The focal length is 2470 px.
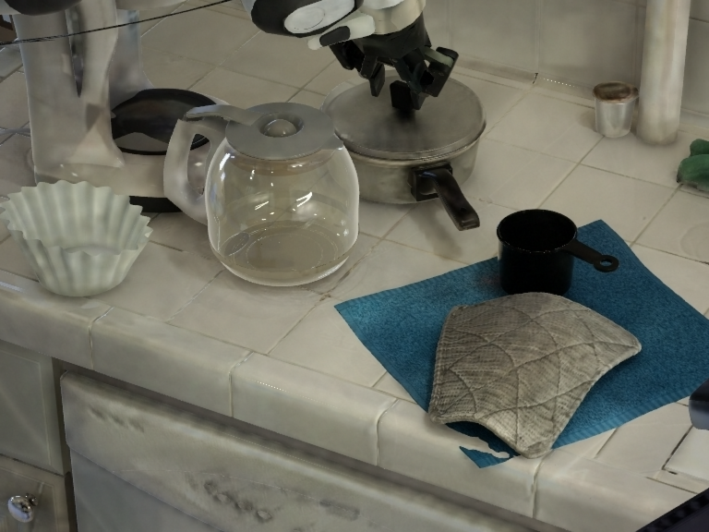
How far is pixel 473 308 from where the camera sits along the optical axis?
2.34m

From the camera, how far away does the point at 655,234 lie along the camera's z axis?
247.4 cm

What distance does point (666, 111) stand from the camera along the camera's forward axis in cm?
259.1

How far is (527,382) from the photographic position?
2.21m

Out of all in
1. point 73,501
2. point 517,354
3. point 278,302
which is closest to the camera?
point 517,354

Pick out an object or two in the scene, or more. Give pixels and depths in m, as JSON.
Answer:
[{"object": "small whitish container", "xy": [619, 106], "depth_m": 2.605}, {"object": "white coffee filter", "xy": [69, 254], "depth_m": 2.339}, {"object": "silver pot", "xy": [446, 168], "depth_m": 2.485}, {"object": "beige quilted pot holder", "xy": [543, 368], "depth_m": 2.220}, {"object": "black measuring cup", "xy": [536, 247], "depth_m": 2.416}, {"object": "paper towel roll", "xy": [665, 23], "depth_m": 2.532}]

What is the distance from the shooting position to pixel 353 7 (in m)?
2.28

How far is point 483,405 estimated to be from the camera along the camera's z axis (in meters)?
2.19

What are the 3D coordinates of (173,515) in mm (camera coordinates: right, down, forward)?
(-178, 246, 2431)

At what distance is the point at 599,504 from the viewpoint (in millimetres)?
2141

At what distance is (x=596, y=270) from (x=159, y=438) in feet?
1.50

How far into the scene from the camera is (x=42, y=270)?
7.810ft

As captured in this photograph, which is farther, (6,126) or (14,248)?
(6,126)

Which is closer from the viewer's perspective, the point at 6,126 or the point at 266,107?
the point at 266,107

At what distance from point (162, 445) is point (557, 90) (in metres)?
0.64

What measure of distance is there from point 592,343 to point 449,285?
0.641 ft

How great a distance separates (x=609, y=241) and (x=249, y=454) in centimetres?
42.9

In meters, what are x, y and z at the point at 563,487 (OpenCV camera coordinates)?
(0.182, 0.192, 2.152)
